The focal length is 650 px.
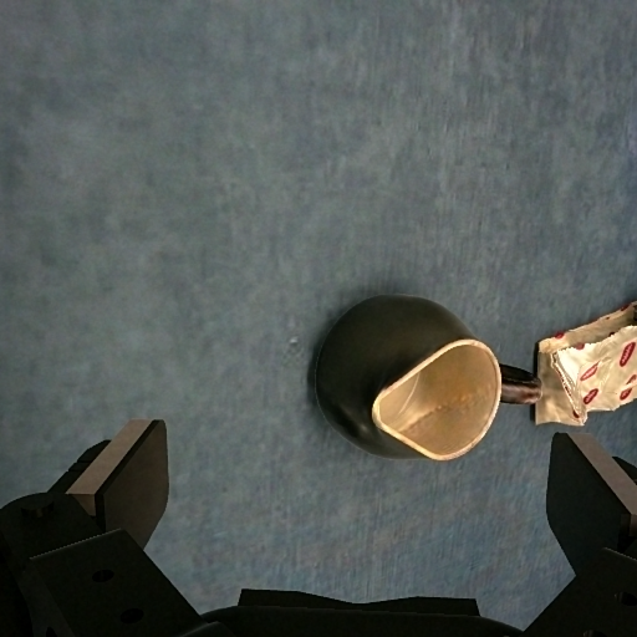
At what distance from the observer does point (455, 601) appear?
0.281ft

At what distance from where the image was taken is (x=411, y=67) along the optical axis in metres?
0.350

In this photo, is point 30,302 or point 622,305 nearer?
point 30,302

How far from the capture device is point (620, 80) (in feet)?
1.457

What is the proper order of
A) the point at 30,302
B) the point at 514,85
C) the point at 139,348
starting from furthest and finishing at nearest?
the point at 514,85 → the point at 139,348 → the point at 30,302

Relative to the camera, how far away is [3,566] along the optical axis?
0.098m

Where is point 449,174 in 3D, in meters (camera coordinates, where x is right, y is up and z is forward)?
(0.076, 0.083, 0.380)

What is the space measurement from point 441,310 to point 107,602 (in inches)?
10.95

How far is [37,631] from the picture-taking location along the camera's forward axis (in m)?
0.084

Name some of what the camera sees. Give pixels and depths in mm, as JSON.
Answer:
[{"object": "black pitcher", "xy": [442, 380], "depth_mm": 385}]

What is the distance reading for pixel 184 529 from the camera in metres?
0.333

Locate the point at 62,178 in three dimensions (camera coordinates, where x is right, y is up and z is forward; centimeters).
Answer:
(-10.5, 5.7, 26.8)

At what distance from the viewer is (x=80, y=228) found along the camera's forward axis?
276 mm

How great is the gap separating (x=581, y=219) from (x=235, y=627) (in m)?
0.433

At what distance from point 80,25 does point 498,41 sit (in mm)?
235

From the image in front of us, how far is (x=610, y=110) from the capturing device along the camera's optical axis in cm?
44.5

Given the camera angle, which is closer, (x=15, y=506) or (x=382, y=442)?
(x=15, y=506)

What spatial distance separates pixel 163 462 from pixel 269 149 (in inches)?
8.03
